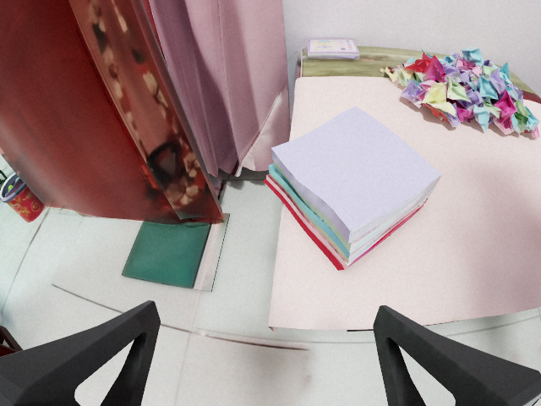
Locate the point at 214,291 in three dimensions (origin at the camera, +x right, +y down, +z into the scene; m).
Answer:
(-0.179, 0.282, 0.783)

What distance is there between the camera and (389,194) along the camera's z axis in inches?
8.86

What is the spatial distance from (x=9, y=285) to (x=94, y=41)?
1437mm

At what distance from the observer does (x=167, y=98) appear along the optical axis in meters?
0.532

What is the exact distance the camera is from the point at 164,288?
80.9cm

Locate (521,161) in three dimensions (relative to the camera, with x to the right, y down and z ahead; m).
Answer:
(0.465, -0.077, 0.315)

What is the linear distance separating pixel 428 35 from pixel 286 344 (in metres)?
1.050

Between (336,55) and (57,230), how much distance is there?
1.513 m

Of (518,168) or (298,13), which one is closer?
(518,168)

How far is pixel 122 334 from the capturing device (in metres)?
0.073

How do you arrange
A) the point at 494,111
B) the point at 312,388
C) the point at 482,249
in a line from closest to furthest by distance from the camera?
the point at 482,249
the point at 494,111
the point at 312,388

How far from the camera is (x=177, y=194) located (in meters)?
0.738

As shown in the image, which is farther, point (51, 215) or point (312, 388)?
point (51, 215)

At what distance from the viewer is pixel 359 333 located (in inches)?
25.09

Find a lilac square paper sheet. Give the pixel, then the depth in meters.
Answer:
[388, 167], 0.246 meters

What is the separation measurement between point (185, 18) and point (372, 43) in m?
0.568

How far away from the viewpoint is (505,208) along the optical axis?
0.269 metres

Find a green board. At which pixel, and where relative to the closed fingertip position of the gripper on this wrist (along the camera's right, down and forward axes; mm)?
(160, 260), offset (-400, 161, 769)

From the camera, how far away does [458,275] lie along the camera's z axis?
0.764 ft
